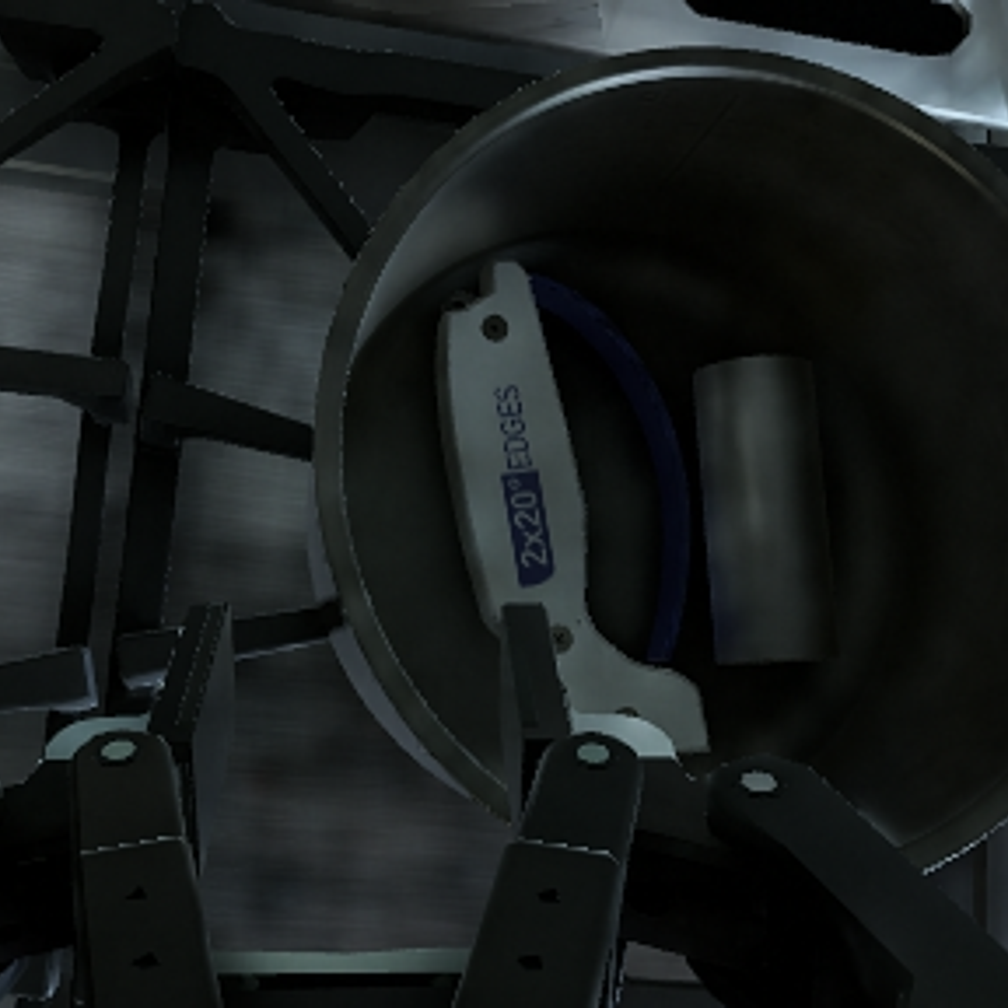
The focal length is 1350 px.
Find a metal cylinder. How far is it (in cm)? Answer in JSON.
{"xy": [785, 509], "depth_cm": 34.0}
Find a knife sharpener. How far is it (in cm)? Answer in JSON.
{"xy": [477, 355], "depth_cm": 35.0}
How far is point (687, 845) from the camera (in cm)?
15.1
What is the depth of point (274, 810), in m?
0.415
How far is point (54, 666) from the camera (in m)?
0.338
